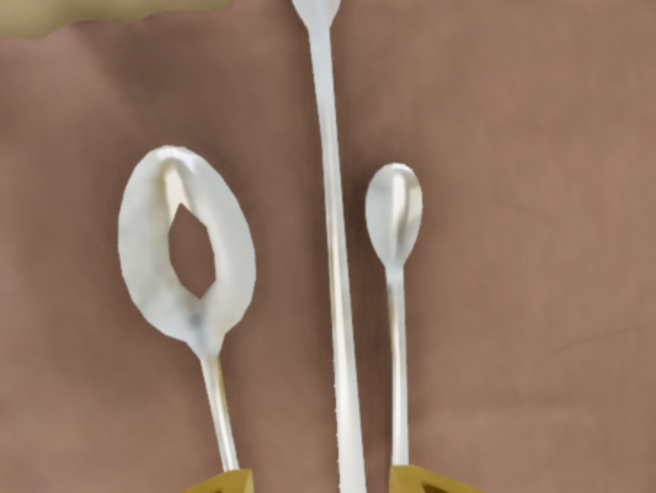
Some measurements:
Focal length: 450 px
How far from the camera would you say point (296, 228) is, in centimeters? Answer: 10.6 centimeters
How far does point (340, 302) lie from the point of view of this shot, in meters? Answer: 0.105 meters
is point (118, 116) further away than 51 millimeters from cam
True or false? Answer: True
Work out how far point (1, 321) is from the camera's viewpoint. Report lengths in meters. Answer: 0.095 meters
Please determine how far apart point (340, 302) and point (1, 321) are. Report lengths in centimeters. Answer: 7.4 centimeters
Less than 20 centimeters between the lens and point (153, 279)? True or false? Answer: True
